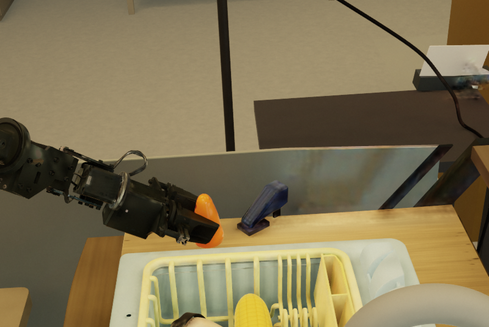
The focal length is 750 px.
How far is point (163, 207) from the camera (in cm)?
75.0
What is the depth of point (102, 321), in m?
0.773
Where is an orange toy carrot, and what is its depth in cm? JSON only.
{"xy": [205, 201], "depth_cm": 76.8}
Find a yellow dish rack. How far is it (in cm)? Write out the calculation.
Position in the image: (329, 289)
Edge pixels: (138, 313), (361, 300)
Apparent size = √((361 - 138)² + (313 - 300)²) = 223 px
Actual size ≈ 18.3 cm
Distance from the camera = focal length · actual size / apparent size = 750 · 18.3 / 223 = 61.5 cm
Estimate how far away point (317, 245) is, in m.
0.696
